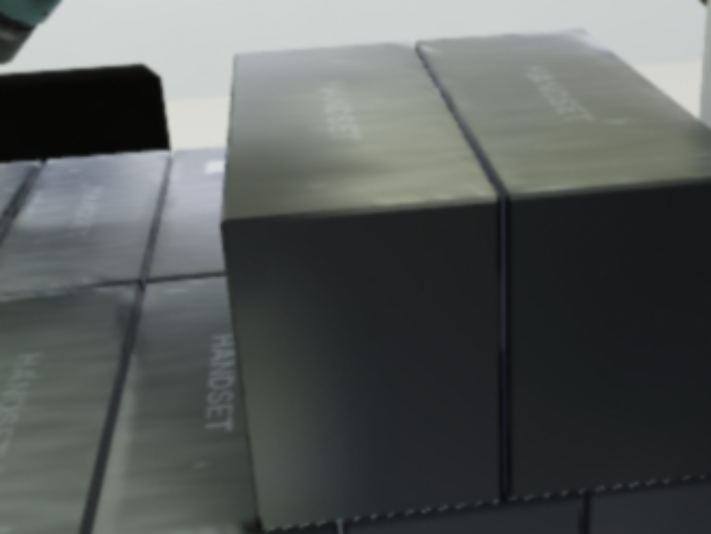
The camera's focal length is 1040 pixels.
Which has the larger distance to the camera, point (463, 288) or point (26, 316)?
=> point (26, 316)
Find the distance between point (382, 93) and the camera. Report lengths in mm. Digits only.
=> 361
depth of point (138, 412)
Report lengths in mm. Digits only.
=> 372
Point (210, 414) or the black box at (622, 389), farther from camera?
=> point (210, 414)
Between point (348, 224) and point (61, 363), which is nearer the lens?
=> point (348, 224)
